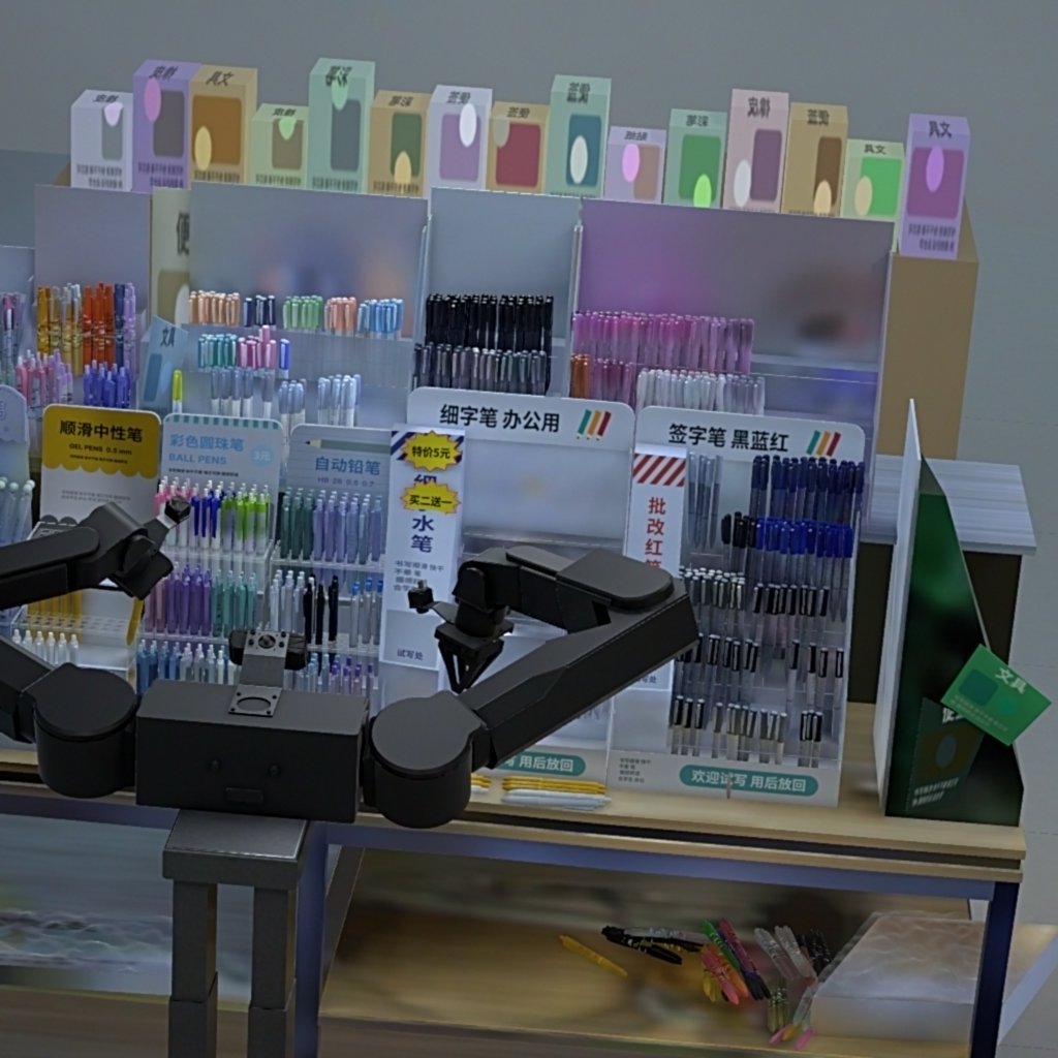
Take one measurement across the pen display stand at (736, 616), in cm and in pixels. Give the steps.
True size ≈ 53.3 cm
Opposite edges: (722, 797), (753, 415)
Apparent size = √((753 − 722)² + (797 − 415)²) = 383 px
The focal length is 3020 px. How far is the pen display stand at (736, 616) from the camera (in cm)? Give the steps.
Depth = focal length × true size / apparent size = 3020 × 53.3 / 383 = 420.3 cm
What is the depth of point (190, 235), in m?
4.34
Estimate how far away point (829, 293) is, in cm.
429.6
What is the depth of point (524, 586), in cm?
388.8
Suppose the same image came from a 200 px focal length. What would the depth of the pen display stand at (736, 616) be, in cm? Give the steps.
Depth = focal length × true size / apparent size = 200 × 53.3 / 383 = 27.8 cm
